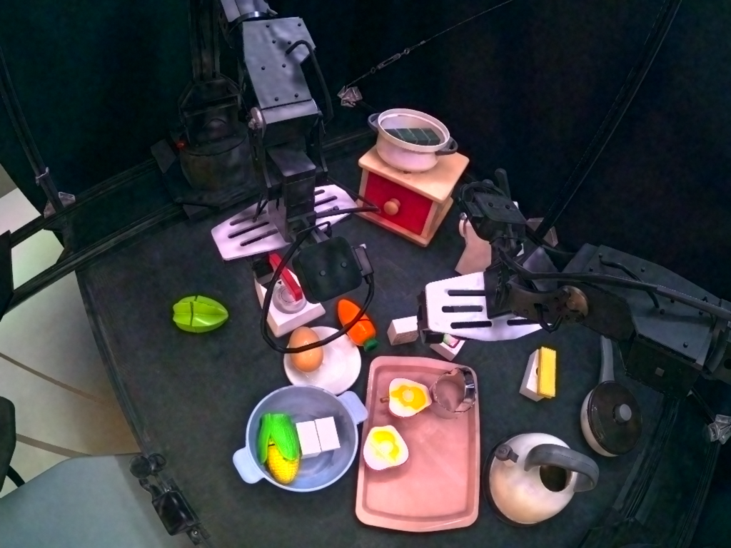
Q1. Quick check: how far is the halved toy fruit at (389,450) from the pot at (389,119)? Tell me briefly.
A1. 49cm

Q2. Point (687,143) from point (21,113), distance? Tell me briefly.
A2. It's about 105cm.

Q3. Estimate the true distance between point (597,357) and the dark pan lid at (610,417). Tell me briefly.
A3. Estimated: 14cm.

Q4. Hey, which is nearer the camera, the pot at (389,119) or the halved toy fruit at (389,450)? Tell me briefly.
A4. That's the halved toy fruit.

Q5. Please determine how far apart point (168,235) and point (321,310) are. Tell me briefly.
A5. Just about 30cm.

